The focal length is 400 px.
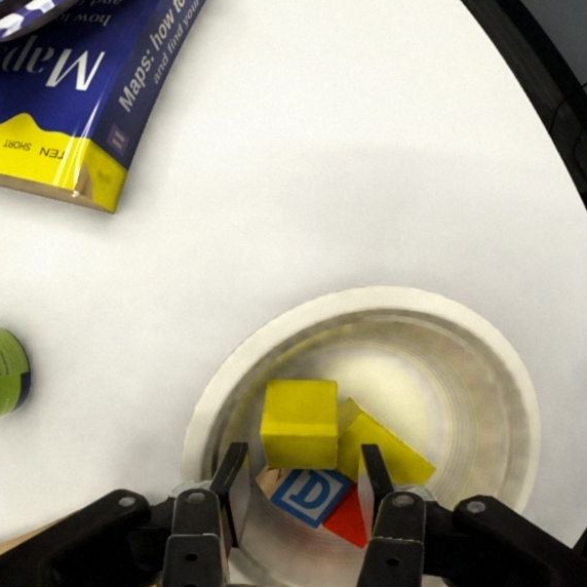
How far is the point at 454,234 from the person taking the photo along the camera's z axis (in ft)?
0.682

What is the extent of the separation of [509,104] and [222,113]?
18.3 centimetres

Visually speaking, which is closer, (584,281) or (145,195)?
(145,195)

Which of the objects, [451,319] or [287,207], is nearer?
[451,319]

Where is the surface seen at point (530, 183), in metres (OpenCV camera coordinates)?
(0.148, -0.071, 0.213)

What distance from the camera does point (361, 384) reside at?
0.196 meters

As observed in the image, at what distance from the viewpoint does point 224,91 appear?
0.200 meters

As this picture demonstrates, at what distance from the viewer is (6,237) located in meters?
0.188

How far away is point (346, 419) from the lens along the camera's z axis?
0.174m

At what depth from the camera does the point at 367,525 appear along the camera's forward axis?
0.350 feet

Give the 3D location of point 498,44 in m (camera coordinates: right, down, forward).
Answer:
(0.686, -0.869, 1.051)

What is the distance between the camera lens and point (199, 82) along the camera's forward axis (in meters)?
0.199

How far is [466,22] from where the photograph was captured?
0.701 ft

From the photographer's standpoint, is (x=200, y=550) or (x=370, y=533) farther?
(x=370, y=533)

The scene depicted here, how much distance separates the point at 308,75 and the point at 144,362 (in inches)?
7.12

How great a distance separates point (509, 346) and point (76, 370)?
21.2 cm

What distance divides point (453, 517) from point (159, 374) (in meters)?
0.156
